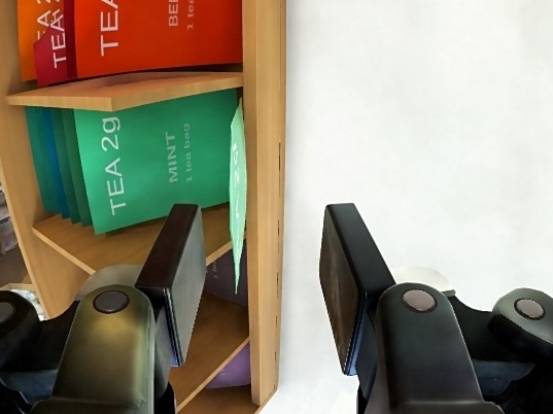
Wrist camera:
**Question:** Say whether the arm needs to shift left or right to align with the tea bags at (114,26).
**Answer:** left

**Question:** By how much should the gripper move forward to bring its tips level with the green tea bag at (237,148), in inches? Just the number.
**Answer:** 1.2

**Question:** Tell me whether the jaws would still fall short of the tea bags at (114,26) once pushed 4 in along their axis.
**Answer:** No

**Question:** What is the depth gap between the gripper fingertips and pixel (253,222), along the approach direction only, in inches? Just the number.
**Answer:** 2.4

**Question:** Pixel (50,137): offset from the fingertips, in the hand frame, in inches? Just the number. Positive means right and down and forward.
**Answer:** (-3.9, -0.6, 2.5)

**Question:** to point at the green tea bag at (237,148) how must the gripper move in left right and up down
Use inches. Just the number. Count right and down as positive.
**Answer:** (-0.3, -0.6)

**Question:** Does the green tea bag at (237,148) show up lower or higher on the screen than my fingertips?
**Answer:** Higher

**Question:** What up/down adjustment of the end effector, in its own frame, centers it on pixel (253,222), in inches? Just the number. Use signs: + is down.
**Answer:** 1.1

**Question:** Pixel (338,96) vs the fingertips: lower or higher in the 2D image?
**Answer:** Higher

